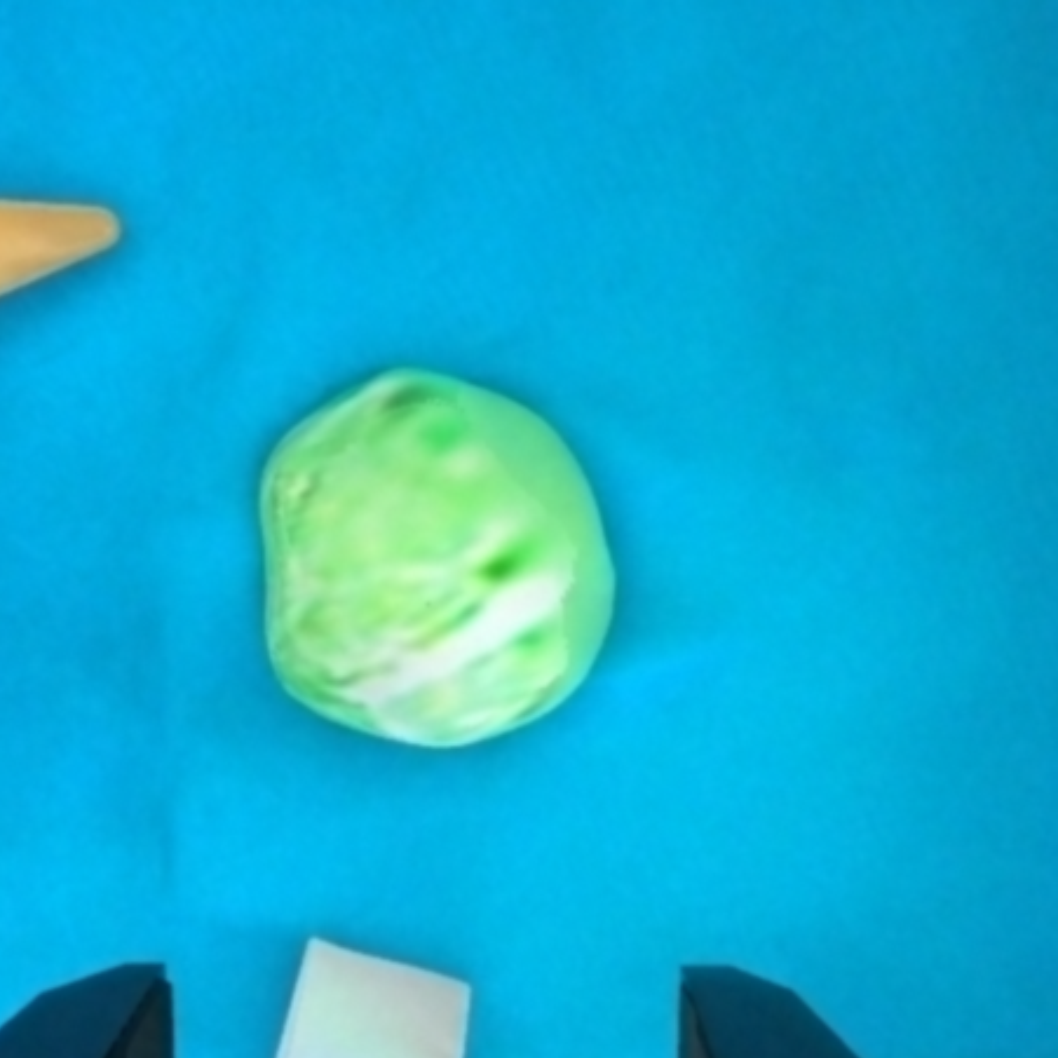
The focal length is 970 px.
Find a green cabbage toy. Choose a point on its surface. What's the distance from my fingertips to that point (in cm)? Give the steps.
Where the fingertips would meet: pixel (419, 1055), depth ≈ 10.3 cm
Green cabbage toy: pixel (430, 592), depth ≈ 13.7 cm
Forward = object depth − fingertip depth = 13.7 − 10.3 = 3.4 cm
Right of the fingertips ≈ -0.1 cm
Down from the fingertips ≈ -4.8 cm
Total distance = √(forward² + right² + down²) = √(3.4² + (-0.1)² + (-4.8)²) = 5.9 cm
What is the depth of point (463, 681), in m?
0.140
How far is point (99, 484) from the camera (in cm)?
16.5
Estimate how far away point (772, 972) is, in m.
0.176
